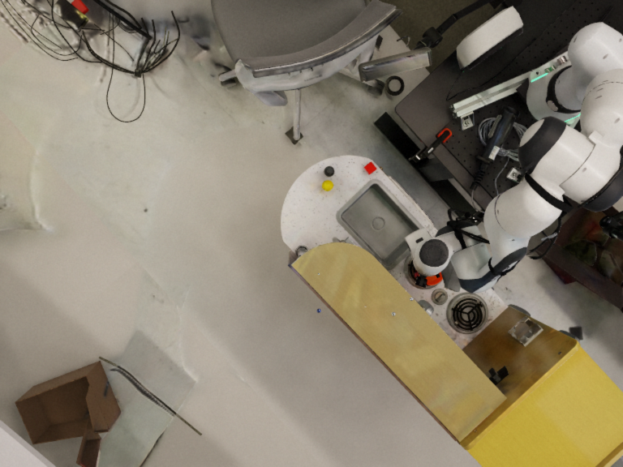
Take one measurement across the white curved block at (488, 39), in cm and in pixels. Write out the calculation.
Real span: about 7.9 cm
Edge pixels: (479, 26), (496, 51)
Apparent span = sqrt((496 - 479)^2 + (51 - 26)^2) = 30 px
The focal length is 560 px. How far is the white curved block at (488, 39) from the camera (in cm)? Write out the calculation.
Depth = focal length * real span / apparent span = 560 * 7.9 / 30 = 147.5 cm
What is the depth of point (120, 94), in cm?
230.9
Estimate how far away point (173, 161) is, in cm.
233.2
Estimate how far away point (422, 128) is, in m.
1.65
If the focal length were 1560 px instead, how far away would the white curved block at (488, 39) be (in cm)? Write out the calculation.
Depth = focal length * real span / apparent span = 1560 * 7.9 / 30 = 410.8 cm
